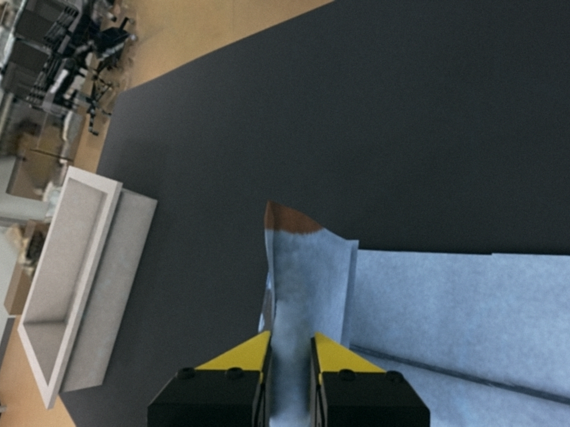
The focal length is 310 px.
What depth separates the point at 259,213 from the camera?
37.3cm

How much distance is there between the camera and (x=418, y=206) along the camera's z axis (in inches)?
9.86

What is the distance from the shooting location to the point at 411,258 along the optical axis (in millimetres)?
237

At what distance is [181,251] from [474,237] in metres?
0.384

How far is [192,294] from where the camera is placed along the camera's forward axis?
0.427 m

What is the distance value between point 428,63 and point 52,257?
755 mm

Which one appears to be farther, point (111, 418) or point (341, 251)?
point (111, 418)

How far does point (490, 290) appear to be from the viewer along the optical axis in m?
0.199

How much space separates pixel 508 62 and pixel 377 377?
0.267 m

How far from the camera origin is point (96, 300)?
1.667 ft

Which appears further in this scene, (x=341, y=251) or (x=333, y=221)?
(x=333, y=221)

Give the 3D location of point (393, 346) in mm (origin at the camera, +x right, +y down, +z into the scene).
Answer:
(83, 102, 232)

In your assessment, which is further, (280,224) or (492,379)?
(492,379)

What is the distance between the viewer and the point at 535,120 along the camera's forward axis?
209 millimetres

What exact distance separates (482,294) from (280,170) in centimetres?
23.8

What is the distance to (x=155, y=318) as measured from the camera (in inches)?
18.66

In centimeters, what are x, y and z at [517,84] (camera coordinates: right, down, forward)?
(17.3, -9.6, 22.1)
